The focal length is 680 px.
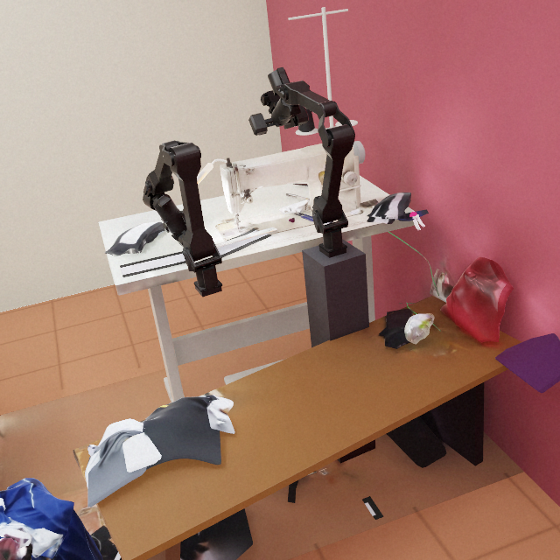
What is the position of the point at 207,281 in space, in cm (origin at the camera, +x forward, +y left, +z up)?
(184.7, 19.7, -0.4)

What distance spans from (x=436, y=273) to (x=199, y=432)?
1.09 metres

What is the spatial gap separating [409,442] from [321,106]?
3.816 feet

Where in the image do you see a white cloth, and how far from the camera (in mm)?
(116, 428), 1710 mm

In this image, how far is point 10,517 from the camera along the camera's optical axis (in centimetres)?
177.4

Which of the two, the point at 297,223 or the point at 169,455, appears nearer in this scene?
the point at 169,455

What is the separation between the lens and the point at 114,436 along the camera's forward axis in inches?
65.04

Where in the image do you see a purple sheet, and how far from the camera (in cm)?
(534, 362), 180.2 cm

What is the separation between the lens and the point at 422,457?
87.64 inches

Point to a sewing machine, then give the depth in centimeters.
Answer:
(274, 168), 215.6 centimeters

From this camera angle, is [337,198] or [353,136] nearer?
[353,136]

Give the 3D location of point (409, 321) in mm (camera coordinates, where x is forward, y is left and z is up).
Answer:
(2005, -382, -123)

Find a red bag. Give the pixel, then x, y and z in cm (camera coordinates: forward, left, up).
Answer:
(468, 308), at (197.3, -55.0, -8.3)

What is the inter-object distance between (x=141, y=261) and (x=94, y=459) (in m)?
0.70

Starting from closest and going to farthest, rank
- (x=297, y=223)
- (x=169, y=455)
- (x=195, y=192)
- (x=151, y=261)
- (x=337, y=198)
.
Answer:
(x=169, y=455) → (x=195, y=192) → (x=337, y=198) → (x=151, y=261) → (x=297, y=223)

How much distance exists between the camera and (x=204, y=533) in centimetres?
204.3

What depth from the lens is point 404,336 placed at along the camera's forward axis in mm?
2000

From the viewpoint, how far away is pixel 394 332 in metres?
2.03

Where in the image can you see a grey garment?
(118, 463)

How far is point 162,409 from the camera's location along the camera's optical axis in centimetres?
182.6

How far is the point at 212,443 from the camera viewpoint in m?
1.65

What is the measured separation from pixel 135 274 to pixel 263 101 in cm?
65.8
